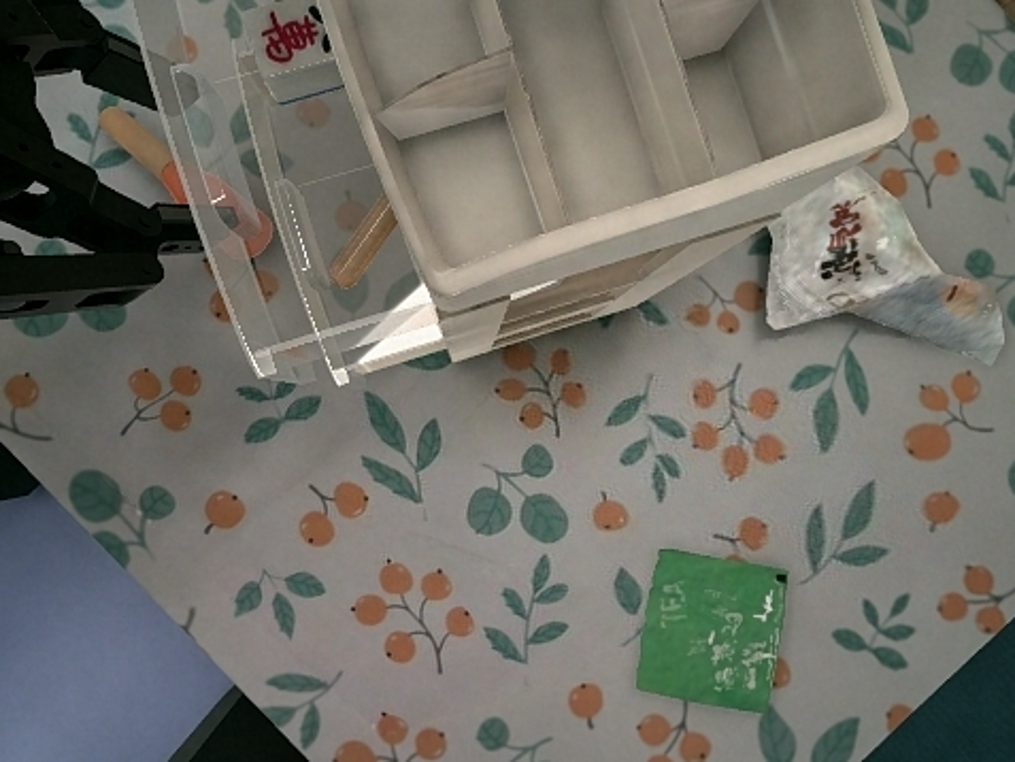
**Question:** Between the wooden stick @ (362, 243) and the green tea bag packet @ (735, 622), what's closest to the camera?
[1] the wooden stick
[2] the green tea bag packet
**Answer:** [1]

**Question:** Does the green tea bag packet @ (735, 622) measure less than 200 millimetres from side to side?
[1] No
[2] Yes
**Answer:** [2]

